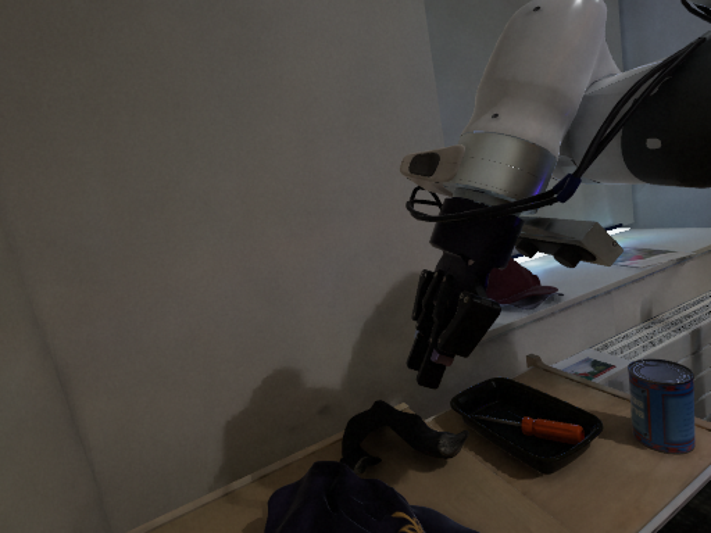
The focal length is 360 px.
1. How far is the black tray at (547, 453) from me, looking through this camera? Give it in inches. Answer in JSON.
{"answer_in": 22.2}
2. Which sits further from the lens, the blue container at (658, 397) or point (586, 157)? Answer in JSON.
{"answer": "blue container at (658, 397)"}
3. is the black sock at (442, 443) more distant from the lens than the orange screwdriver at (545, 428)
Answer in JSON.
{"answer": false}
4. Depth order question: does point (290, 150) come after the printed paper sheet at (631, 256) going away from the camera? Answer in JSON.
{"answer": false}
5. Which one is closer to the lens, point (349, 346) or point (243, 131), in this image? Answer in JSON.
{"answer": "point (243, 131)"}
